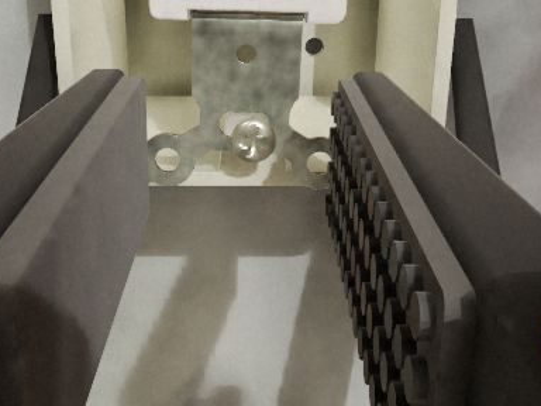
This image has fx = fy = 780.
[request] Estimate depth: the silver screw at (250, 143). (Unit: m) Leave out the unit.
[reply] 0.117
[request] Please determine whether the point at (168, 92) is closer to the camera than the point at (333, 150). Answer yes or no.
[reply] no
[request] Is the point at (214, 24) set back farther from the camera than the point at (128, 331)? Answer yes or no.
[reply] no
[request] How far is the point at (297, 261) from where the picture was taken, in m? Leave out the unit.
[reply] 0.186
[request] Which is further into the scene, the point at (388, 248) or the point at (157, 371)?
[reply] point at (157, 371)
